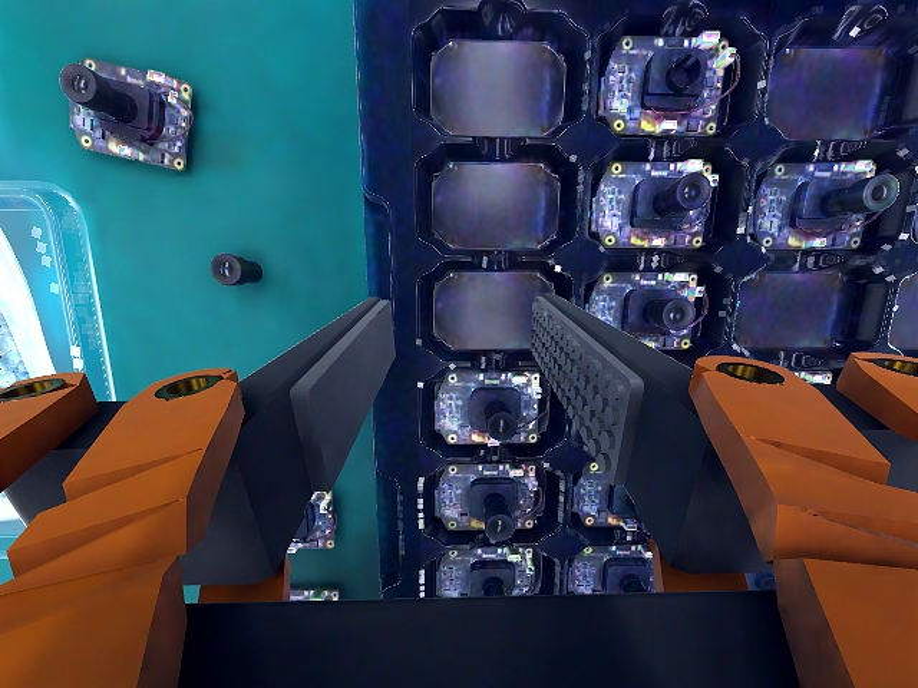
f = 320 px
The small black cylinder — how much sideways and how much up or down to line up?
You'd go 104 mm to the left and 14 mm up.
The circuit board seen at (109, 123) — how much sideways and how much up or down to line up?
You'd go 161 mm to the left and 77 mm up.
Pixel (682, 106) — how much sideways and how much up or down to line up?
You'd go 100 mm to the right and 83 mm up.
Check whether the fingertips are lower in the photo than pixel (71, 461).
No.
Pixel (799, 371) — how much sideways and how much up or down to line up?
You'd go 179 mm to the right and 40 mm down.
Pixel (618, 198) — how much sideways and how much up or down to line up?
You'd go 76 mm to the right and 45 mm up.
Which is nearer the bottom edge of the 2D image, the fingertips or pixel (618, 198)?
The fingertips are closer to the bottom edge than pixel (618, 198).
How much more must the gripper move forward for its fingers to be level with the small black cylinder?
About 42 mm, forward only.
